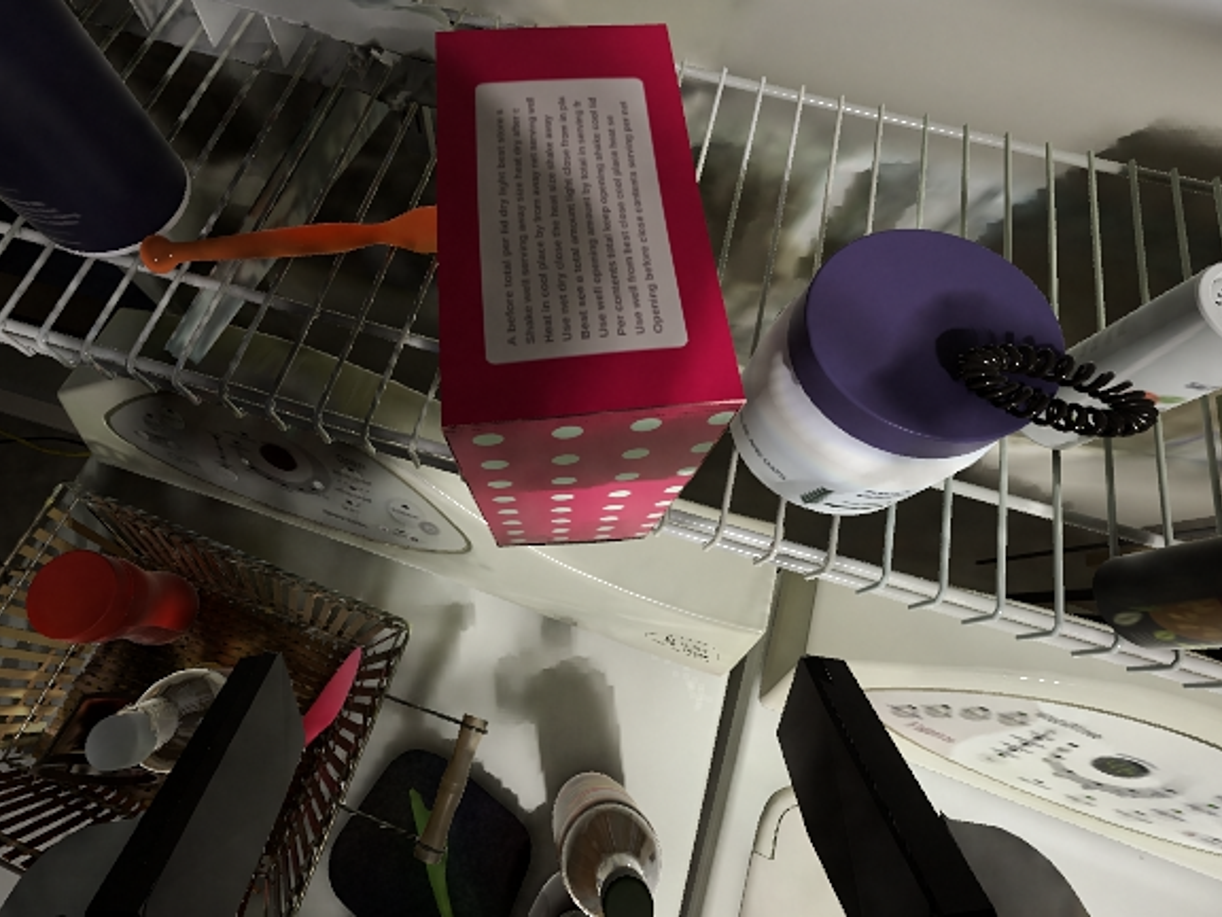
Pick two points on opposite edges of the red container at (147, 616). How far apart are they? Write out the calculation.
Actual span ~ 6.2 cm
Edges: (140, 642), (161, 571)
Apparent span = sqrt((161 - 140)**2 + (642 - 571)**2) = 74 px
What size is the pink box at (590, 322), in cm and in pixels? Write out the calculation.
Actual span ~ 17.1 cm
Edges: (578, 25), (599, 543)
Apparent span = sqrt((599 - 578)**2 + (543 - 25)**2) = 518 px
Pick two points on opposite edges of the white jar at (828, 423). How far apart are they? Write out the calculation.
Actual span ~ 8.4 cm
Edges: (748, 362), (918, 492)
Apparent span = sqrt((918 - 748)**2 + (492 - 362)**2) = 214 px
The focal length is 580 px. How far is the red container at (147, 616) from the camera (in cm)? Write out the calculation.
Distance from the camera = focal length * actual span / apparent span = 580 * 6.2 / 74 = 48.6 cm
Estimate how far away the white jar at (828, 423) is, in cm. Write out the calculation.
Distance from the camera = focal length * actual span / apparent span = 580 * 8.4 / 214 = 22.8 cm
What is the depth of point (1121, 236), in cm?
41.7
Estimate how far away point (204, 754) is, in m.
0.078
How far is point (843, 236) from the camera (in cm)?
48.8
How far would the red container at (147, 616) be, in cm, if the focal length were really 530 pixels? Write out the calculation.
Distance from the camera = focal length * actual span / apparent span = 530 * 6.2 / 74 = 44.4 cm
